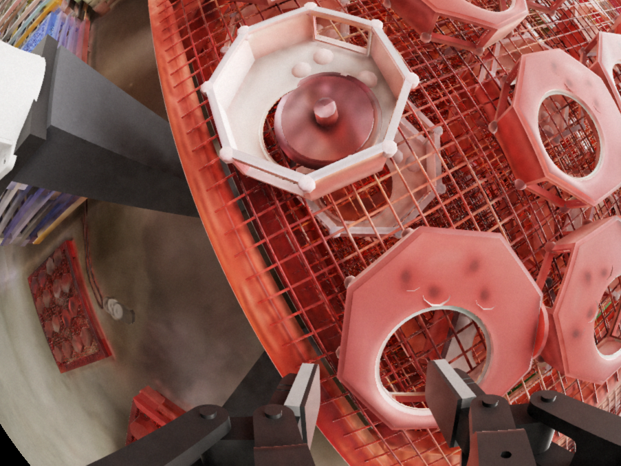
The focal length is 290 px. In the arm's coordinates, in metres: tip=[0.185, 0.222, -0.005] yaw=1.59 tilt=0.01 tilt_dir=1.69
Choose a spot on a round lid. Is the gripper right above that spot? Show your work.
Round lid: pixel (346, 111)
Spot straight below the gripper: (369, 362)
Gap right in the picture ≈ -0.011 m
Gap up in the picture ≈ 0.144 m
Picture right, in the arm's axes = (cos(yaw), sin(yaw)) = (cos(1.59), sin(1.59)) = (-0.019, 1.000)
Picture up, in the arm's axes = (-sin(yaw), cos(yaw)) = (-1.000, -0.019)
Move = gap right · picture right + gap up · picture up = -0.011 · (-0.019, 1.000) + 0.144 · (-1.000, -0.019) = (-0.144, -0.014) m
Target = tip + move = (0.185, 0.222) + (-0.144, -0.014) = (0.041, 0.208) m
Length of the move = √((-0.144)² + (-0.014)²) = 0.145 m
Lined up (within 0.02 m)? 0.145 ≥ 0.02, so no
